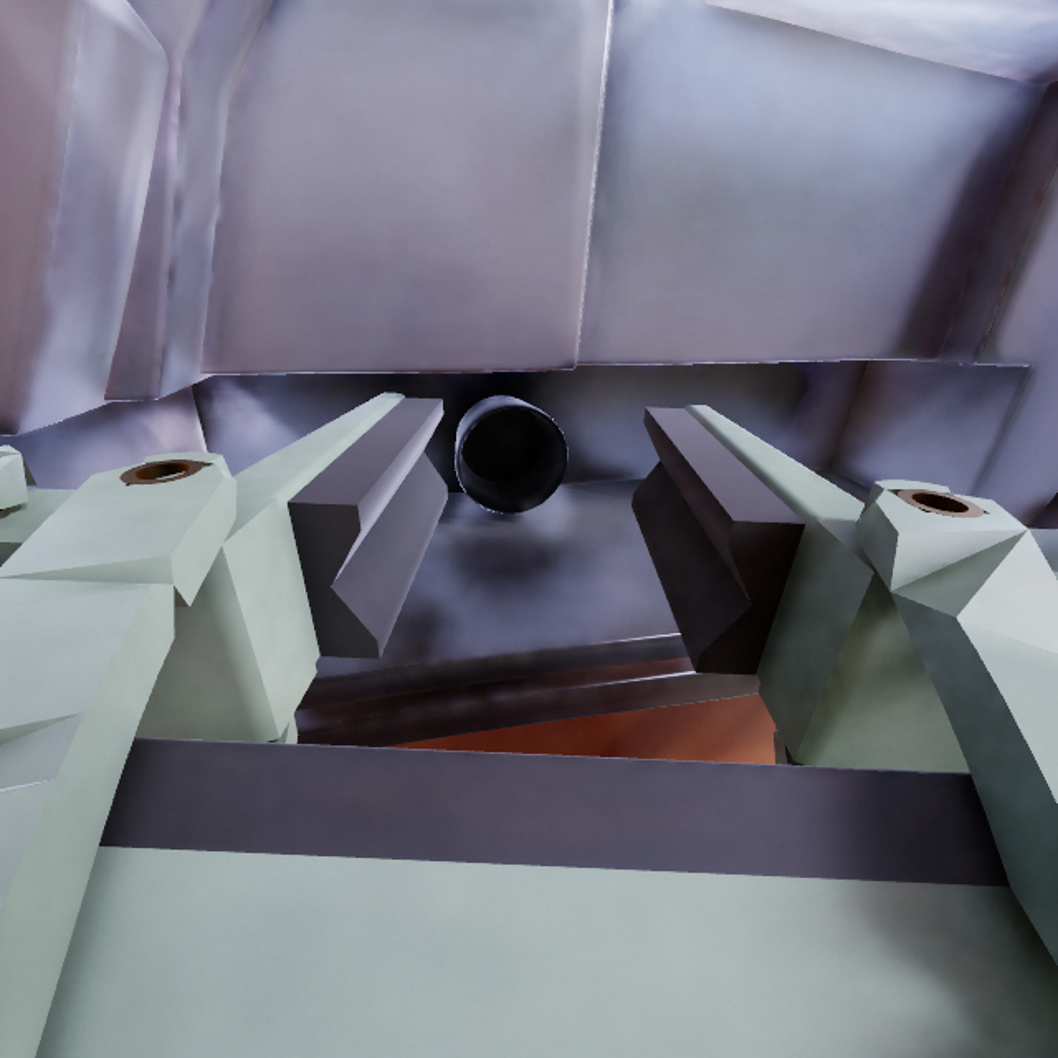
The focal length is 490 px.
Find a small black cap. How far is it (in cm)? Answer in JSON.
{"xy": [511, 460], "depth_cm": 13.9}
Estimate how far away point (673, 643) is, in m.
0.093
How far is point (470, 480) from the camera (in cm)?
13.0
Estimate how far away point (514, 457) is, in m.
0.139
